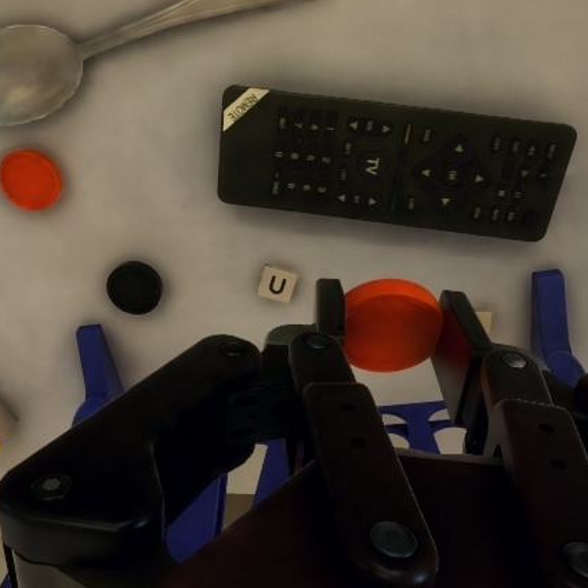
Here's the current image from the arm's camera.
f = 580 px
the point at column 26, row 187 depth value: 30.5 cm
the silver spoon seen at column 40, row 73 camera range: 28.3 cm
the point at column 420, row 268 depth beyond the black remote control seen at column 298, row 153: 5.1 cm
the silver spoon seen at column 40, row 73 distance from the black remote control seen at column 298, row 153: 13.5 cm
